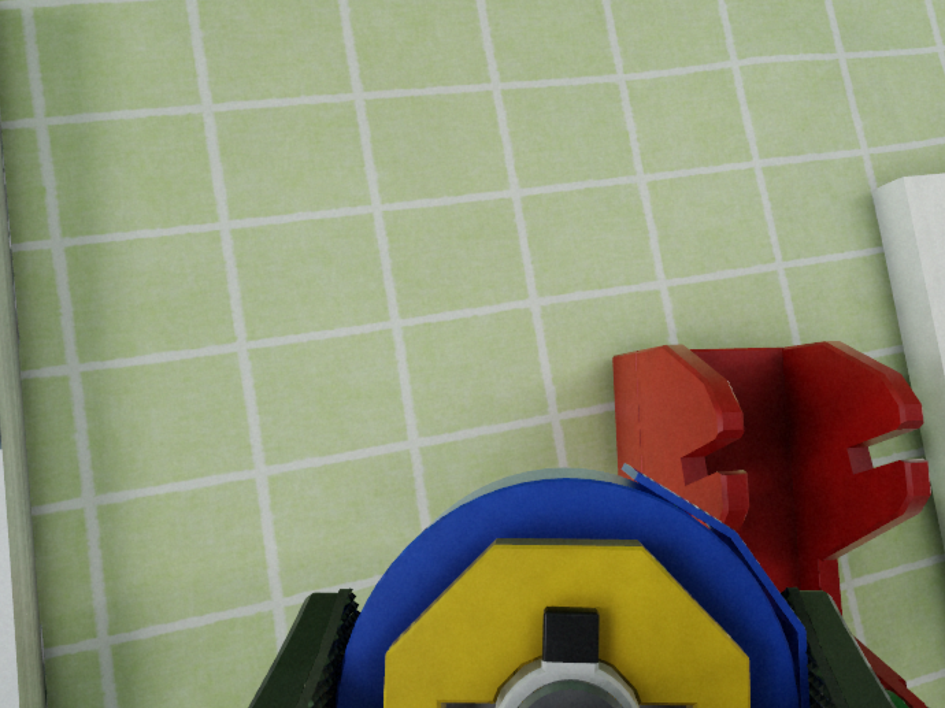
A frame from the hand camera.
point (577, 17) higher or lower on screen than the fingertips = higher
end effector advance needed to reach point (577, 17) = 22.3 centimetres
